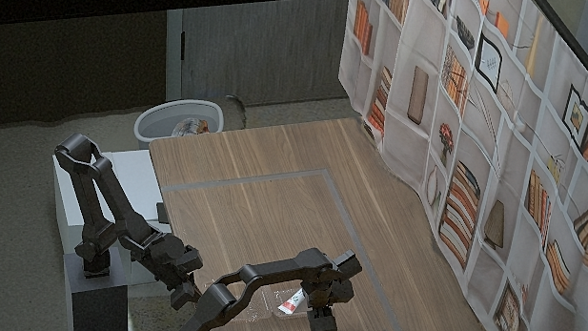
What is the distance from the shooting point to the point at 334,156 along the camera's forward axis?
3722 mm

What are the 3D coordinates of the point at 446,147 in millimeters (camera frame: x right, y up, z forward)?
(389, 46, 3354)

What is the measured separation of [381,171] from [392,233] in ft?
0.830

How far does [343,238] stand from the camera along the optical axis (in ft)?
11.374

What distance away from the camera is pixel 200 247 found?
340.4 centimetres

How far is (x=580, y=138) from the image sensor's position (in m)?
2.640

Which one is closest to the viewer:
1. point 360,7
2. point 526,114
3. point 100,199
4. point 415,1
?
point 526,114

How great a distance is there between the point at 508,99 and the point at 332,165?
832 mm

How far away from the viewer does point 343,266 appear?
3045 mm

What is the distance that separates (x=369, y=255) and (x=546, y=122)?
781mm

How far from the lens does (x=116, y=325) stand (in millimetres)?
3373

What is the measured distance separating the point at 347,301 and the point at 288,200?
510 millimetres

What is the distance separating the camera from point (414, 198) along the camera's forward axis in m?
3.608

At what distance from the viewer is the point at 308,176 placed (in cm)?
364.8

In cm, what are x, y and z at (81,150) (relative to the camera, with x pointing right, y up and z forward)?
(-50.1, 3.6, 308.9)

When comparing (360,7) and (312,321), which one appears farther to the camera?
(360,7)

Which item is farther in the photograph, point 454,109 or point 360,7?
point 360,7

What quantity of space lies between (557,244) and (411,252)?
2.316ft

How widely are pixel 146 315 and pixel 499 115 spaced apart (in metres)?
1.779

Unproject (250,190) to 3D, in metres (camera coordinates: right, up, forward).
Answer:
(-0.120, -0.068, 3.588)

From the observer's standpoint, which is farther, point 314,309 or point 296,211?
point 296,211

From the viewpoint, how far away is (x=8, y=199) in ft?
15.641

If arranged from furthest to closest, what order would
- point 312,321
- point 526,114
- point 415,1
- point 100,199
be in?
point 100,199 → point 415,1 → point 312,321 → point 526,114
